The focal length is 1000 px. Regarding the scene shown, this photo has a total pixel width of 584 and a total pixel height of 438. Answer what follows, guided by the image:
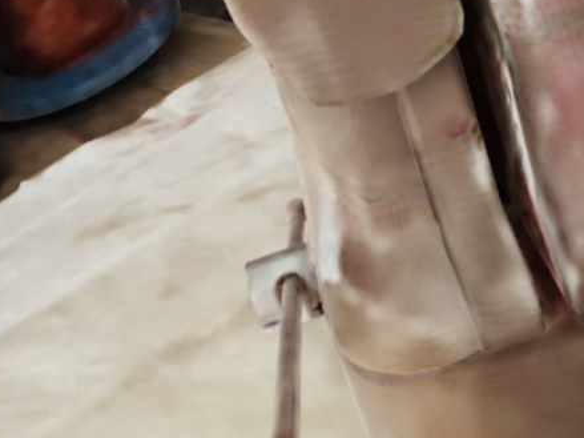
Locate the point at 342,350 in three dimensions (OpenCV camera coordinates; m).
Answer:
(0.008, 0.021, 0.157)

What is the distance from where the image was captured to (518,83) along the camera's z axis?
140 mm

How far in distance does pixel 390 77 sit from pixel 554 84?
0.081 ft

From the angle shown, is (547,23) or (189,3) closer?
(547,23)

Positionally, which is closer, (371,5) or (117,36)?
(371,5)

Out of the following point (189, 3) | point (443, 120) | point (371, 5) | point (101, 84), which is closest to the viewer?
point (371, 5)

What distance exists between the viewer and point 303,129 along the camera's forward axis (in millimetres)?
146

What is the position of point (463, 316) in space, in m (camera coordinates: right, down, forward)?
(0.025, 0.014, 0.147)

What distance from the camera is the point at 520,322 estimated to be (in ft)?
0.484

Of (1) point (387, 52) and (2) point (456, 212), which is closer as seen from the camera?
(1) point (387, 52)

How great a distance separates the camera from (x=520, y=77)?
0.138 metres

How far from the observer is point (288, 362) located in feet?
0.499

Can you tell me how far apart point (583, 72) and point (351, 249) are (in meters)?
0.042

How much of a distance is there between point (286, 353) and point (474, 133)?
0.044 m

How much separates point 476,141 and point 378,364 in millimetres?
36

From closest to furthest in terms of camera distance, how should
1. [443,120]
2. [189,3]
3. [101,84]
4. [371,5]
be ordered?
[371,5] → [443,120] → [101,84] → [189,3]

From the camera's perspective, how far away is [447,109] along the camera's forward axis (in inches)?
5.59

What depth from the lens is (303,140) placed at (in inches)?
5.82

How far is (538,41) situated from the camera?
0.132m

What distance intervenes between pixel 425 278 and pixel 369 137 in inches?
0.87

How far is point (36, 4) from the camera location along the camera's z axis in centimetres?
58.0

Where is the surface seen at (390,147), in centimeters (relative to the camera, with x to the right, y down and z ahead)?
(1.4, -1.1, 14.7)
